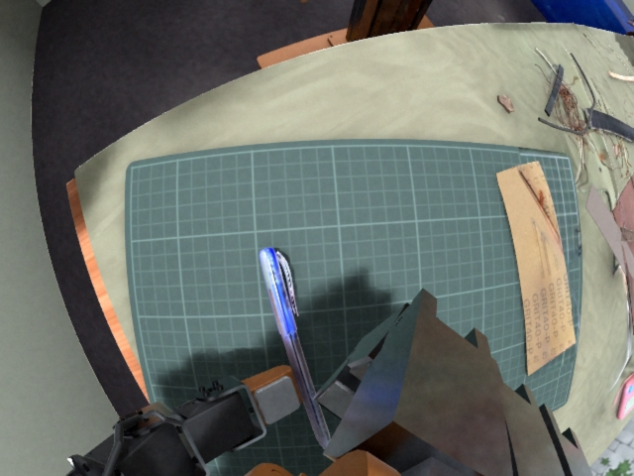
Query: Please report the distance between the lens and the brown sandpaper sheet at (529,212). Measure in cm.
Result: That's 22.4 cm.
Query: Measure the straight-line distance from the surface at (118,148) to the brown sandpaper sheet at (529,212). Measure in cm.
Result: Estimated: 38.2 cm.
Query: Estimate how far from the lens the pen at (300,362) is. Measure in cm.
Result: 16.3 cm.
